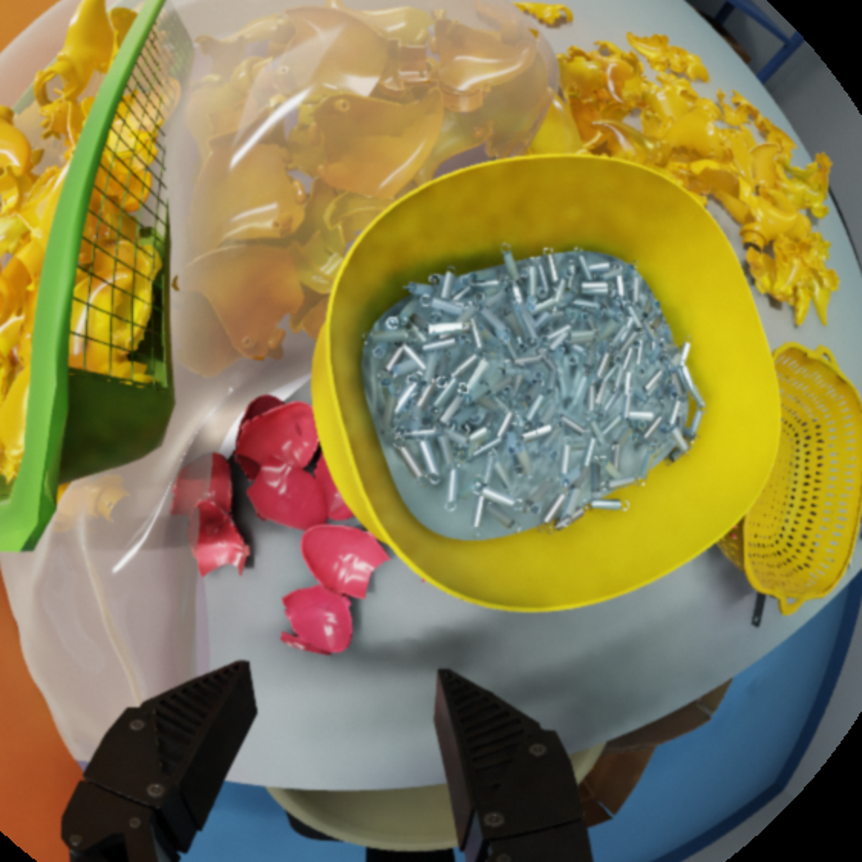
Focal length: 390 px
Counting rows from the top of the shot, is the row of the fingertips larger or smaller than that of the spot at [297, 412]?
Larger.
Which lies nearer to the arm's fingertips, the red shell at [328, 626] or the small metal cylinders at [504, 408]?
The red shell.
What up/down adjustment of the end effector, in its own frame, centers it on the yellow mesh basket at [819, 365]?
14 cm up.
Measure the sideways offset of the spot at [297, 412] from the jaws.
3 cm left.
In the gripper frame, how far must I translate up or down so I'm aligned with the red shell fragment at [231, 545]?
3 cm up.
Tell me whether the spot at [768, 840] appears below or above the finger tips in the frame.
Below.
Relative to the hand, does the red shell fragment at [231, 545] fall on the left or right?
Left.
